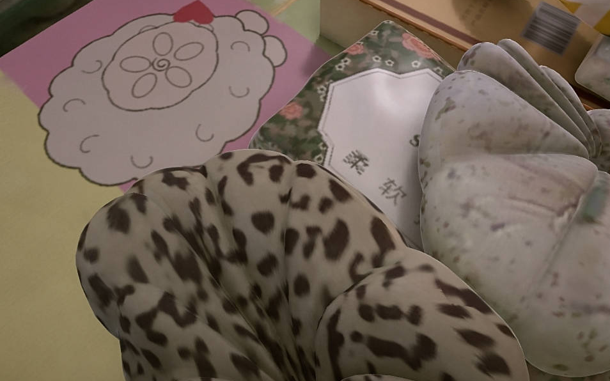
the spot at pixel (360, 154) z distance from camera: 151 millimeters
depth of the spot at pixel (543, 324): 112 millimeters
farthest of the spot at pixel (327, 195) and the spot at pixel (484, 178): the spot at pixel (484, 178)
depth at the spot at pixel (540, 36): 249 millimeters
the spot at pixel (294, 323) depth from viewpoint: 90 millimeters
